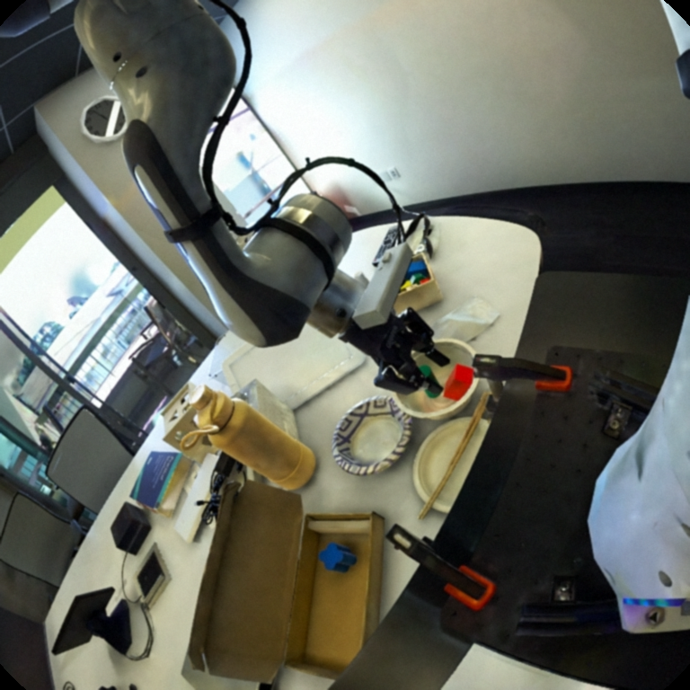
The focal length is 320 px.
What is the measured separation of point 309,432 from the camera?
0.655 m

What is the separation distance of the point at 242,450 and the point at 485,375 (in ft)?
1.218

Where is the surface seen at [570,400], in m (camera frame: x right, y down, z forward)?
(0.223, 0.054, 0.262)

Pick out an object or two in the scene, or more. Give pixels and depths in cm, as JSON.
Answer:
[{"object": "black tablet", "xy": [95, 604], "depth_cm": 44.5}, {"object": "open cardboard box", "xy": [242, 610], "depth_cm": 32.9}, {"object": "chair", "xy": [75, 537], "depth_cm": 99.7}, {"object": "red block", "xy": [456, 383], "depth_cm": 47.2}, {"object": "water bottle", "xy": [255, 430], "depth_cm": 48.3}, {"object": "patterned paper bowl", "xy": [357, 434], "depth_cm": 58.0}]

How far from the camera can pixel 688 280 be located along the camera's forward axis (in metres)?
0.240

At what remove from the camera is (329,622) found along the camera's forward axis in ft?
1.167

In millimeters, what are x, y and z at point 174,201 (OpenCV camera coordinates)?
(-129, -108, 205)

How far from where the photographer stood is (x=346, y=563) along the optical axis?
15.64 inches

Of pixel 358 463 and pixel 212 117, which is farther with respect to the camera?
pixel 358 463

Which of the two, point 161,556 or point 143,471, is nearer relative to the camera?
point 161,556

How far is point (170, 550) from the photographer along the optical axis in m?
0.617

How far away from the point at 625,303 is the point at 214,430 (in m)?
0.558

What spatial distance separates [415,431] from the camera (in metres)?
0.523

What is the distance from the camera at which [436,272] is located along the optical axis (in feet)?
2.567

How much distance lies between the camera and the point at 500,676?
0.133 m

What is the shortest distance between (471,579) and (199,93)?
432 mm

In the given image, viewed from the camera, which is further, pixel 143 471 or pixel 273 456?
pixel 143 471

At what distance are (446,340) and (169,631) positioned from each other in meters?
0.864
